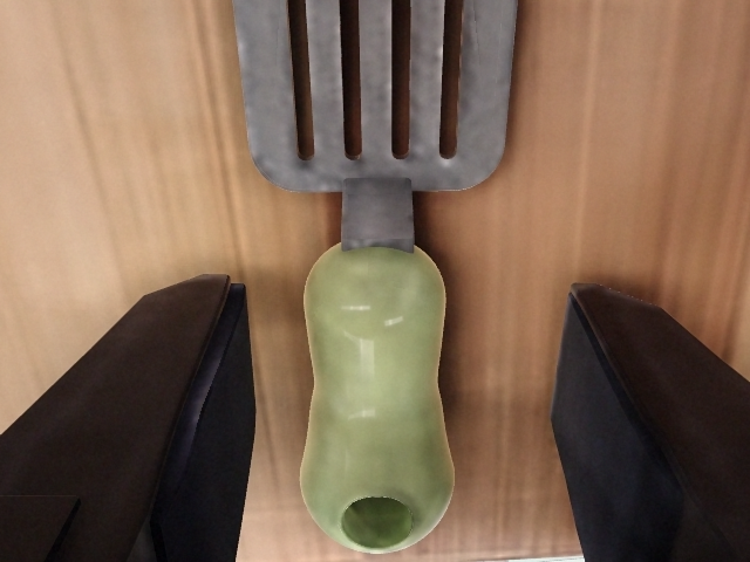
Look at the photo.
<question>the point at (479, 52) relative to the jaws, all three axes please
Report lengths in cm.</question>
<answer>To get to the point at (479, 52): 0.9 cm to the right, 3.9 cm up and 1.0 cm forward.</answer>
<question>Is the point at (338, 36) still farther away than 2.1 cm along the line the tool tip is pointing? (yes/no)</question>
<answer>No.</answer>
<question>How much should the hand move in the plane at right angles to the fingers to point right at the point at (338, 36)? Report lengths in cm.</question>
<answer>Slide 0.8 cm to the left and 4.1 cm up.</answer>
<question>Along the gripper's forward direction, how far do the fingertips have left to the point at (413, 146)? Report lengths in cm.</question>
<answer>Close to 1.1 cm.</answer>
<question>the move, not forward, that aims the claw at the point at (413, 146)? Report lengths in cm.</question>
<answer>Correction is 0.1 cm to the right and 2.7 cm up.</answer>
